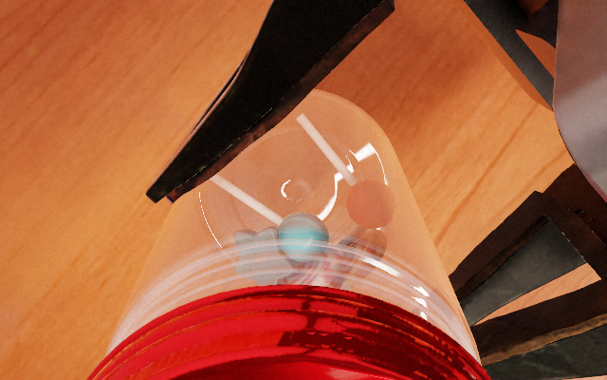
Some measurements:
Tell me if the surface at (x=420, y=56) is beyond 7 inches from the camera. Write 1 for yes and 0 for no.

1

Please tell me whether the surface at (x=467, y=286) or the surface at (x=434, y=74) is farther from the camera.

The surface at (x=434, y=74).

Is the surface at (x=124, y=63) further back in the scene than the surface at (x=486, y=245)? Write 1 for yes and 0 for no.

1

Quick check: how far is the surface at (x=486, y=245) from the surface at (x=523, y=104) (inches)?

3.5 inches.

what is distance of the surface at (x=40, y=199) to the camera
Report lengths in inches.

9.8 inches.

